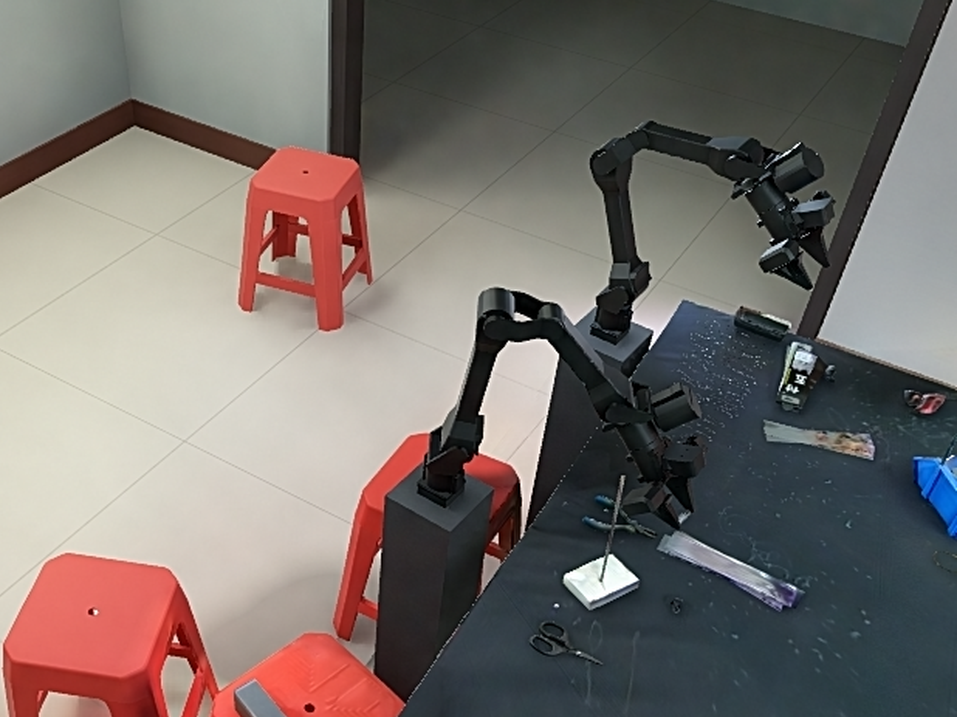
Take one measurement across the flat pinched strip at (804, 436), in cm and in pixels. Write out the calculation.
Actual span ≈ 19.9 cm
Edges: (765, 427), (873, 452)
Span in the image = sqrt((873 - 765)^2 + (452 - 427)^2) = 111 px
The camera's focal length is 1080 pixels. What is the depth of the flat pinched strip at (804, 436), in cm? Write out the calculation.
Depth = focal length * actual span / span in the image = 1080 * 19.9 / 111 = 193.6 cm
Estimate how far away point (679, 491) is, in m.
1.815
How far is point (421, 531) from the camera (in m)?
1.896
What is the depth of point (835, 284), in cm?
323.3
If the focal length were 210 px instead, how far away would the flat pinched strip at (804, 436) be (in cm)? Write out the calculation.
Depth = focal length * actual span / span in the image = 210 * 19.9 / 111 = 37.6 cm
